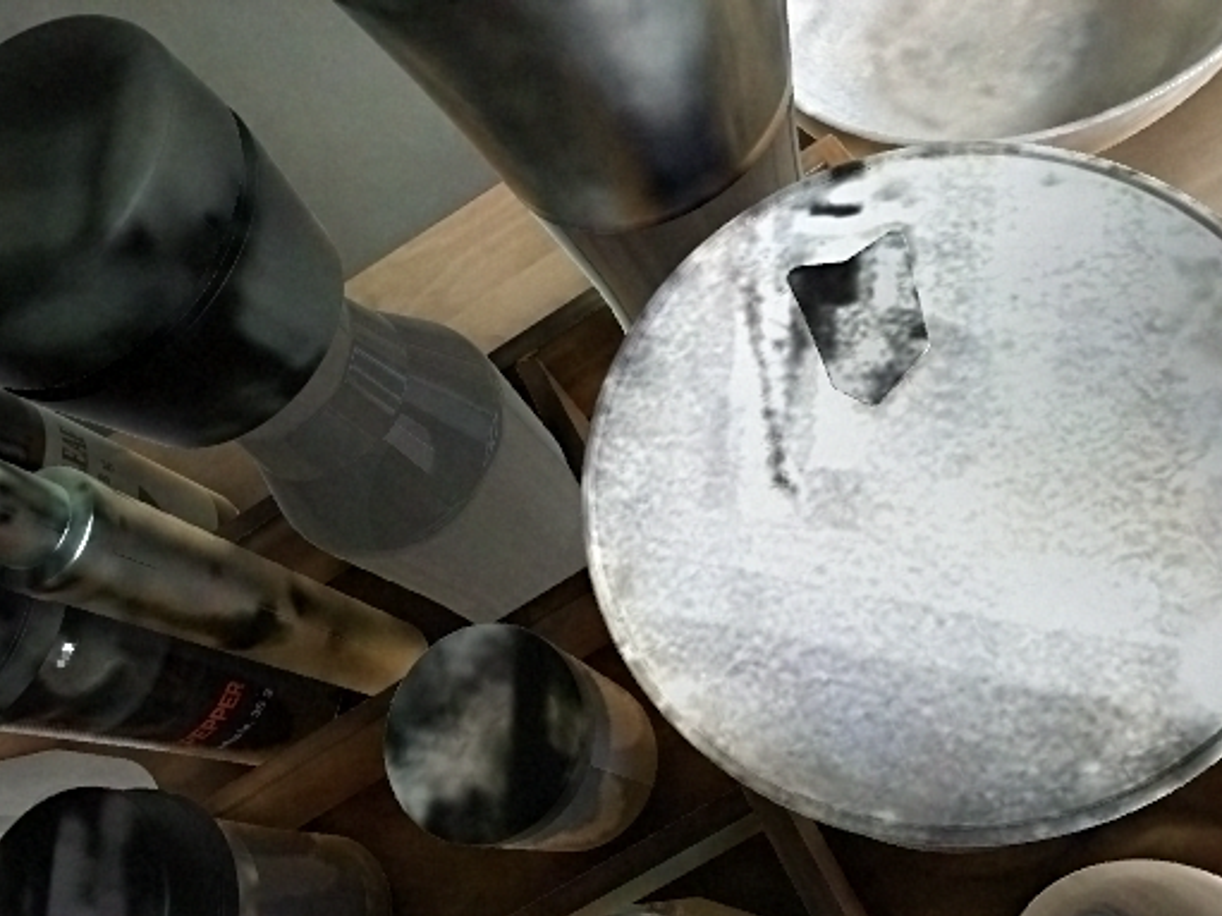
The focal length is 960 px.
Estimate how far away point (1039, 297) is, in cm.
11.3
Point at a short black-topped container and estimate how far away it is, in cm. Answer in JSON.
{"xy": [233, 910], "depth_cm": 19.2}
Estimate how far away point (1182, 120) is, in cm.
27.2
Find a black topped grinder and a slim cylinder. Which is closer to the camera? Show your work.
Black topped grinder: at (84, 137), depth ≈ 12.1 cm
Slim cylinder: at (178, 572), depth ≈ 18.9 cm
Depths: 12.1 < 18.9
Answer: black topped grinder
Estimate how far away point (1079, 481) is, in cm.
10.5
